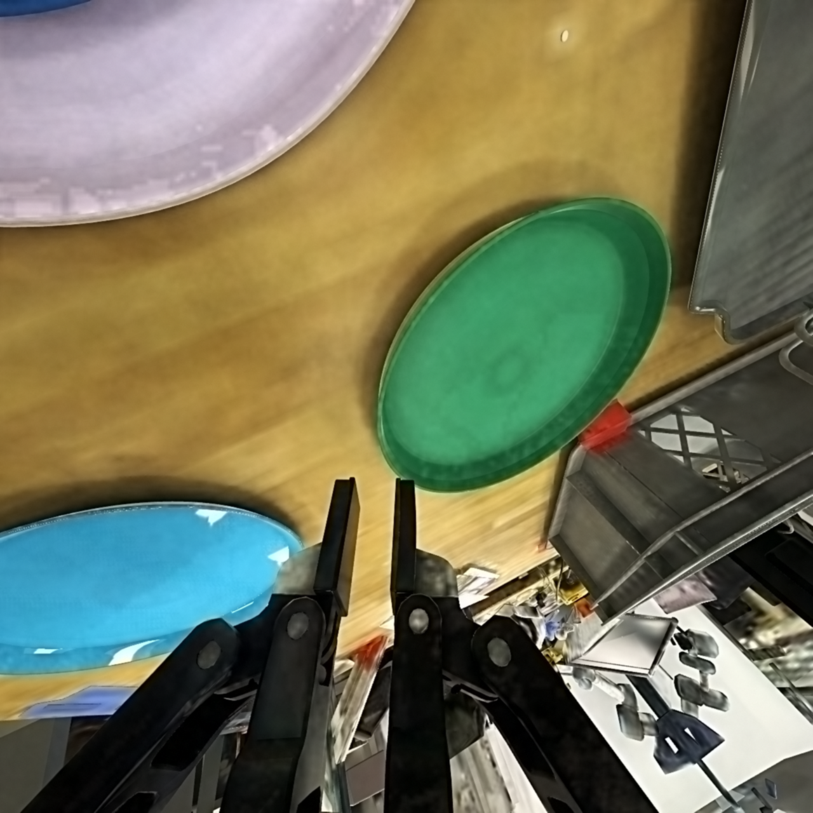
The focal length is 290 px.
Figure out the distance from the fingertips to the green plate at (549, 359). Reply in plain English.

The Euclidean distance from the gripper fingertips to the green plate at (549, 359) is 5.8 inches.

Could you estimate how far the grey plastic bin at (646, 512) is from the fingertips of the gripper? Reply in plain English.

From the end effector fingertips to the grey plastic bin at (646, 512) it is 9.7 inches.

Fingertip proximity: the spot at pixel (223, 11) or the spot at pixel (798, 122)? Reply in plain English.

Between the spot at pixel (223, 11) and the spot at pixel (798, 122), the closer to the fingers is the spot at pixel (223, 11).

Please find the distance between the spot at pixel (800, 92) and the gripper's fingertips. Reply in plain English.

The gap between the jaw tips and the spot at pixel (800, 92) is about 9.3 inches.

